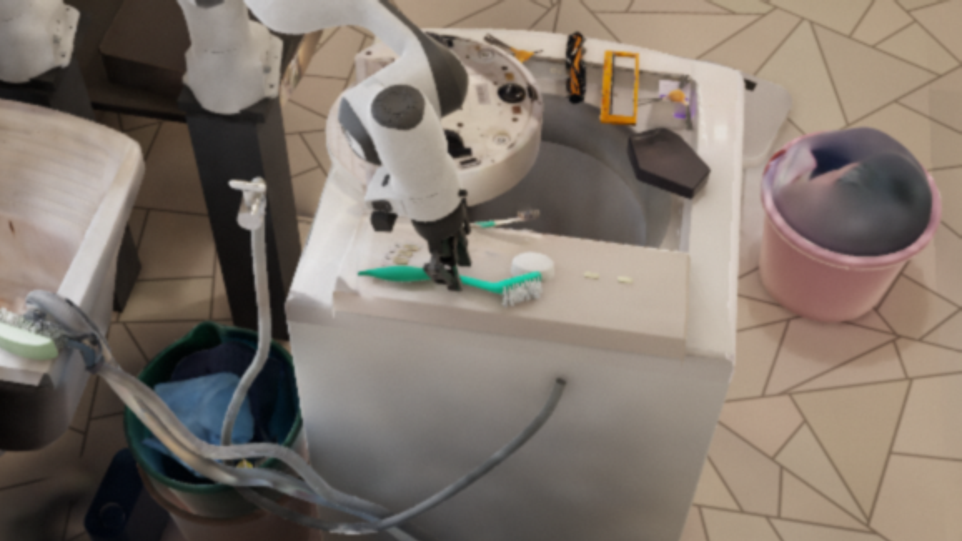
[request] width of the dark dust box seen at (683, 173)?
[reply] 0.14 metres
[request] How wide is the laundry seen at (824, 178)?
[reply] 0.34 metres
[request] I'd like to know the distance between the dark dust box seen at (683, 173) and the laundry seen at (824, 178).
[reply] 0.88 metres
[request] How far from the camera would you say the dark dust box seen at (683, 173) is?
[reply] 2.08 metres
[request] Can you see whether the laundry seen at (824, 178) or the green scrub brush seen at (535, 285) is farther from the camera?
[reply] the laundry
